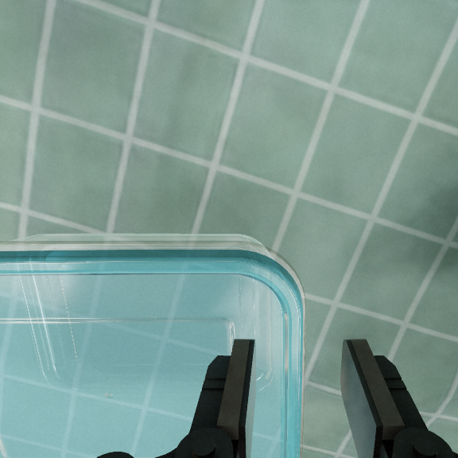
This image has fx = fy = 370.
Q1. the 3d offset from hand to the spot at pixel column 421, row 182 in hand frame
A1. right: 0.060 m / up: 0.049 m / forward: 0.071 m

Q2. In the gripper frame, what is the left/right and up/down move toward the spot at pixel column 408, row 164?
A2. right: 0.053 m / up: 0.057 m

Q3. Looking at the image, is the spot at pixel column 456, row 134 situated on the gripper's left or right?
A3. right

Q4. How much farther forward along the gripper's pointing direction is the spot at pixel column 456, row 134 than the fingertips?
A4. 0.071 m

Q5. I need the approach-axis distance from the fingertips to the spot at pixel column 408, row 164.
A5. 0.071 m

